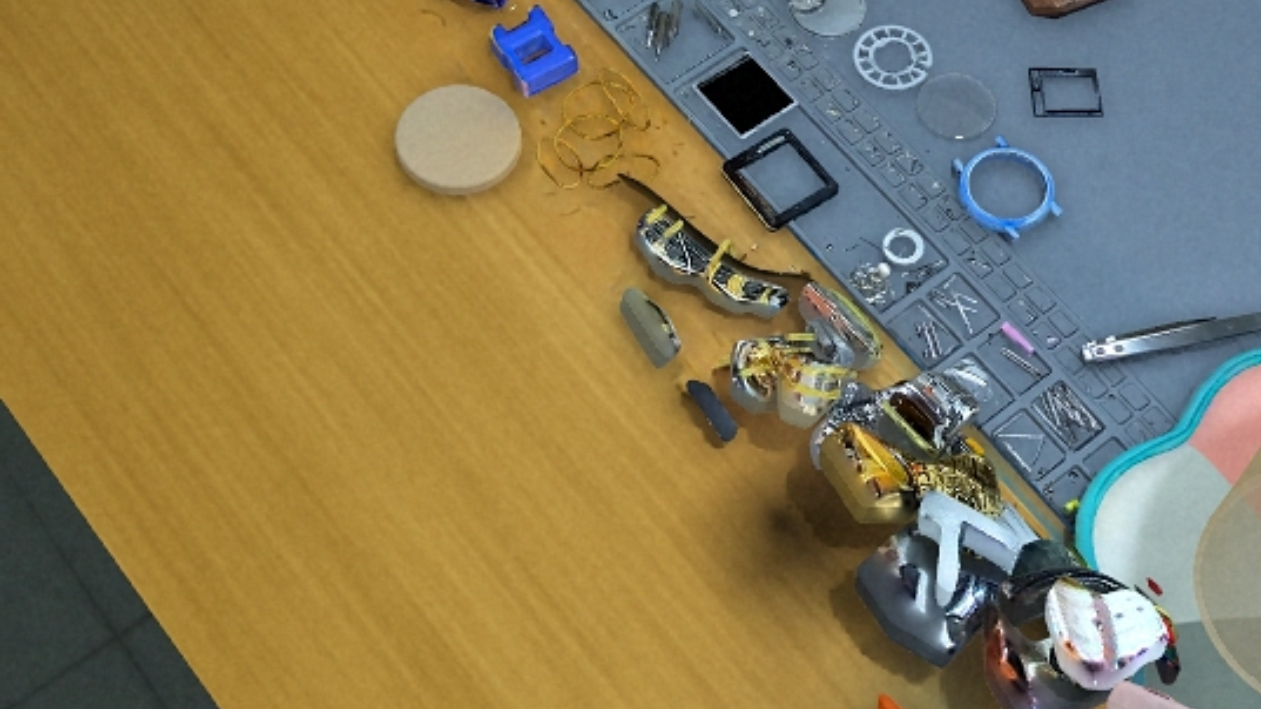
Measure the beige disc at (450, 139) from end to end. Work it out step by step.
Actual size ~ 5.6 cm
Endpoints: (394, 139), (520, 139)
Apparent size = 520 - 394 = 126 px
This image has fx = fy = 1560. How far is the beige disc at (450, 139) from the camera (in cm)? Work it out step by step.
Distance = focal length * actual size / apparent size = 1560 * 5.6 / 126 = 69.3 cm
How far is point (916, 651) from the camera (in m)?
0.583
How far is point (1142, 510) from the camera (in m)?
0.625
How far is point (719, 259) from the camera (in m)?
0.670
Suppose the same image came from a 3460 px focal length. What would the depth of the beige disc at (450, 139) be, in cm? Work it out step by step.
Distance = focal length * actual size / apparent size = 3460 * 5.6 / 126 = 153.8 cm
